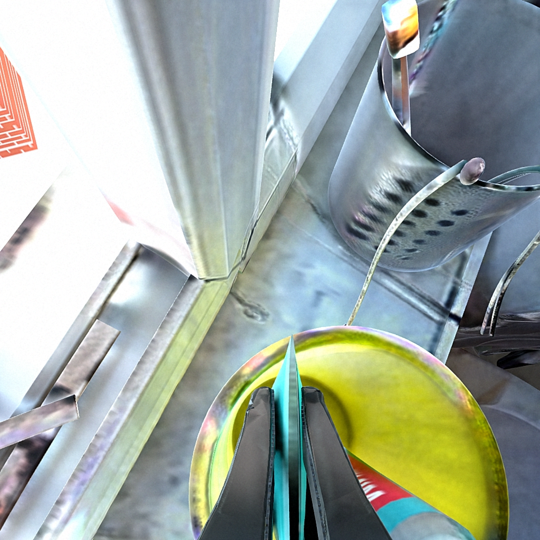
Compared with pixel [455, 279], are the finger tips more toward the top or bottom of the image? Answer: Bottom
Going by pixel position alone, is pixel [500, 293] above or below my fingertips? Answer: Above
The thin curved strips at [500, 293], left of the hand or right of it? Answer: Right
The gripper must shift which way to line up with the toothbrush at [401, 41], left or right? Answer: Right
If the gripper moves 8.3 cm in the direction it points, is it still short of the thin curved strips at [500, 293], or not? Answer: Yep
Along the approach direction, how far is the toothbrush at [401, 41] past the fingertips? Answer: Approximately 12.4 cm
